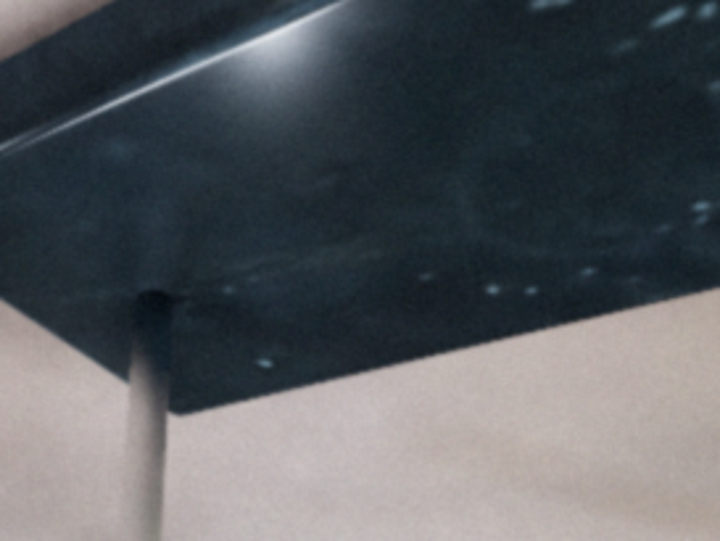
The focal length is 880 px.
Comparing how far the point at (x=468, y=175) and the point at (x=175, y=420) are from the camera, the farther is the point at (x=175, y=420).
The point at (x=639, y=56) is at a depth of 15.3 cm.
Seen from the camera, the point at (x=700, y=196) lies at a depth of 18.5 cm.
